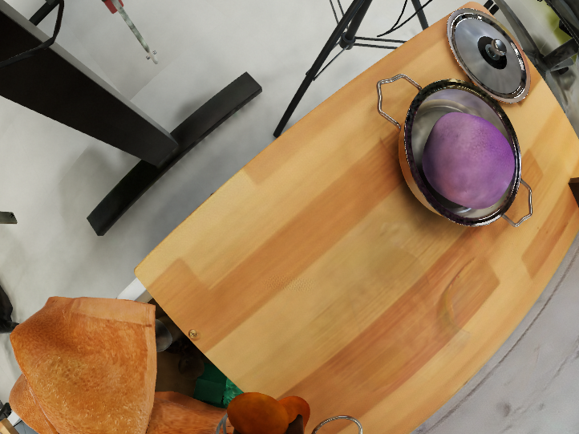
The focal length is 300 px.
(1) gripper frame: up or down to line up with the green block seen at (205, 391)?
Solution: Down
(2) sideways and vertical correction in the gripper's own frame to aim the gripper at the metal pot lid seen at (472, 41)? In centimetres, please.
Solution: 16.9 centimetres to the right / 25.6 centimetres up
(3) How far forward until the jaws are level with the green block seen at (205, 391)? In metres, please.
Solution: 0.151 metres
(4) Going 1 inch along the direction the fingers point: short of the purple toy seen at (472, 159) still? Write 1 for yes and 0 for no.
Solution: 0
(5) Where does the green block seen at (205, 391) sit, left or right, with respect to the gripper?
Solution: Left
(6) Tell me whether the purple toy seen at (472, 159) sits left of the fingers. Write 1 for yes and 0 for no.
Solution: 0
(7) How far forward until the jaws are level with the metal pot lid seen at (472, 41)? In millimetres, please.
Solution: 58 millimetres
